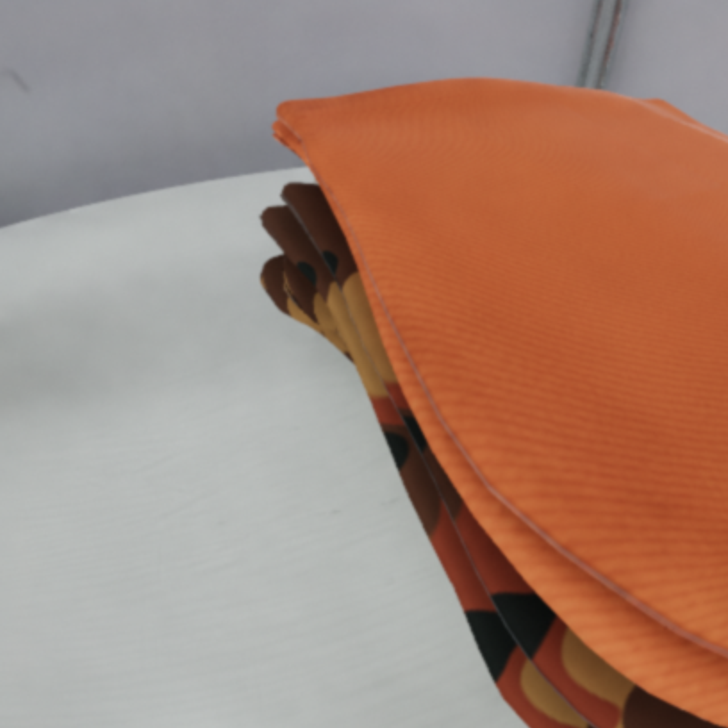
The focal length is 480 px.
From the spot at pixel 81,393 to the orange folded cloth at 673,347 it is 26.0 cm.
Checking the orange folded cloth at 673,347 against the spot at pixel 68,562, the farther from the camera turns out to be the spot at pixel 68,562.
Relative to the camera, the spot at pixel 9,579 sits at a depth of 15.7 cm.
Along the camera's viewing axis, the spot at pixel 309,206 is 14.1 cm out.
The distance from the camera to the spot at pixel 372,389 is 11.0 cm.
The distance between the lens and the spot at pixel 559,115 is 16.8 cm.
